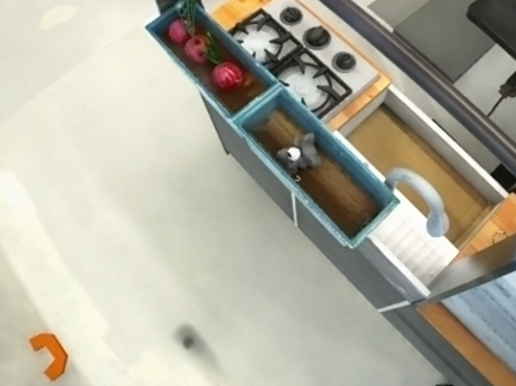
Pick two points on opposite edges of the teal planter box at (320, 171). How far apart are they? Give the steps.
Real span ~ 26.4 cm
Opposite edges: (252, 103), (376, 227)
Span in pixels = sqrt((376 - 252)**2 + (227 - 103)**2) = 175 px
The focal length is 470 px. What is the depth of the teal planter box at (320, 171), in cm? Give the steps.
Depth = focal length * real span / span in pixels = 470 * 26.4 / 175 = 70.9 cm
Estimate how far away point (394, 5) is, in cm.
173.3
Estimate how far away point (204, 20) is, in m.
0.820
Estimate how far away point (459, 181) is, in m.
0.942
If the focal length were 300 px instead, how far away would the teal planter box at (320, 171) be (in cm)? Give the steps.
Depth = focal length * real span / span in pixels = 300 * 26.4 / 175 = 45.3 cm
